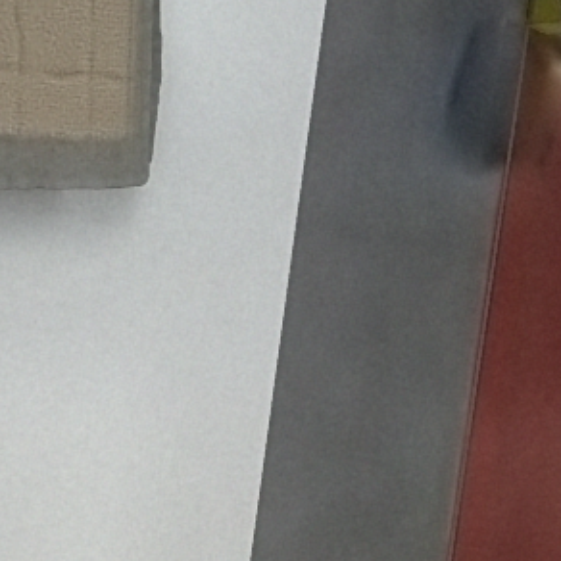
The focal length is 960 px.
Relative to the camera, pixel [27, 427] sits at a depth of 36.4 cm.
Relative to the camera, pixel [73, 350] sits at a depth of 37.4 cm.
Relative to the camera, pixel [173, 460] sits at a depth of 42.2 cm.
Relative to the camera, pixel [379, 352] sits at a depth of 188.1 cm.
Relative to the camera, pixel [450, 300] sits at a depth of 203.6 cm.
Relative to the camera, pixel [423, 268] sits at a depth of 195.0 cm.
